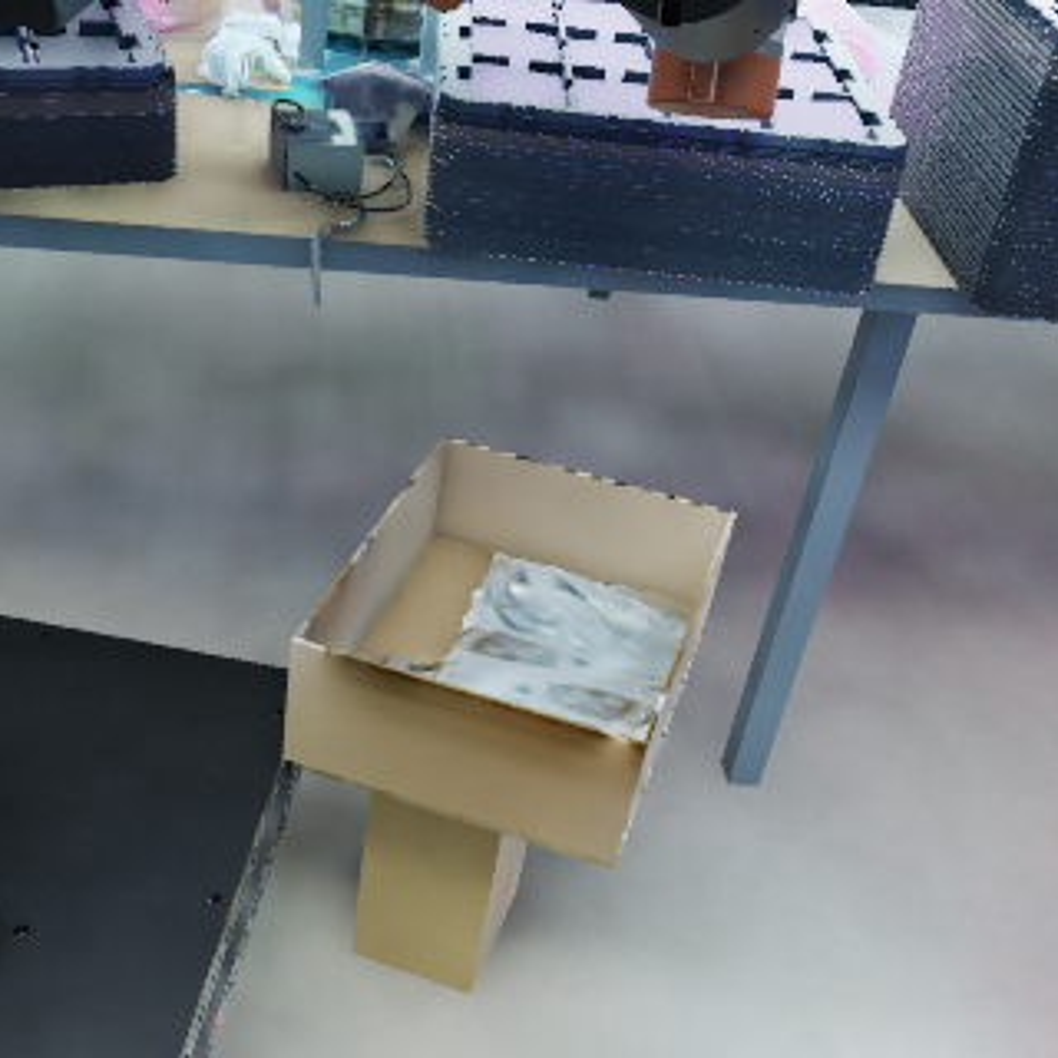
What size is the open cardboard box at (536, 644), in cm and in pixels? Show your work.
Real size ≈ 31.0 cm
Edges: (337, 581), (680, 690)
Size in pixels = √((680 − 337)² + (690 − 581)²) = 360 px
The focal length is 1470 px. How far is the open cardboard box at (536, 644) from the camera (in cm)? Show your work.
Distance from the camera = focal length × real size / size in pixels = 1470 × 31.0 / 360 = 126.6 cm
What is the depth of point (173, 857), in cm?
119.7
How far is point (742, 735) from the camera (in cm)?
179.3
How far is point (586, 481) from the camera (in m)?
1.43
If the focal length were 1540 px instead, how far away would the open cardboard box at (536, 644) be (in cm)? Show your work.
Distance from the camera = focal length × real size / size in pixels = 1540 × 31.0 / 360 = 132.6 cm
